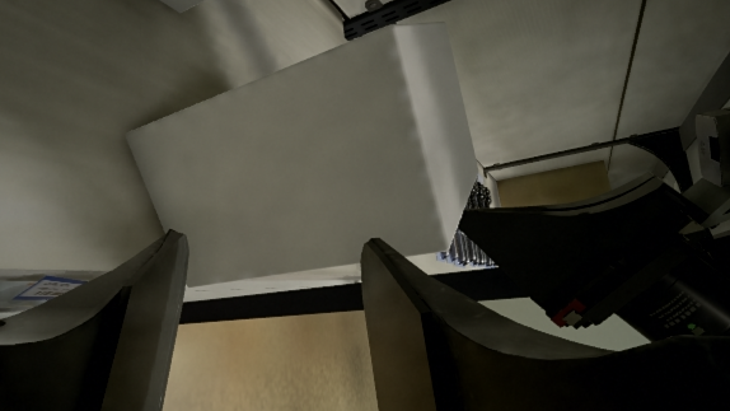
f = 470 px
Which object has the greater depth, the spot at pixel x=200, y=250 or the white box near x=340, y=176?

the spot at pixel x=200, y=250

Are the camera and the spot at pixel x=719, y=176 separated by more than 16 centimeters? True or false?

true

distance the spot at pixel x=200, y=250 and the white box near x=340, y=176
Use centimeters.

approximately 9.0 centimeters

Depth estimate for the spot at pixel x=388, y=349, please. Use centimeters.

approximately 11.9 centimeters

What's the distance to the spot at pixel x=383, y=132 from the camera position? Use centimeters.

approximately 18.7 centimeters

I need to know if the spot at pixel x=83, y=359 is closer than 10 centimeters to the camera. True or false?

true

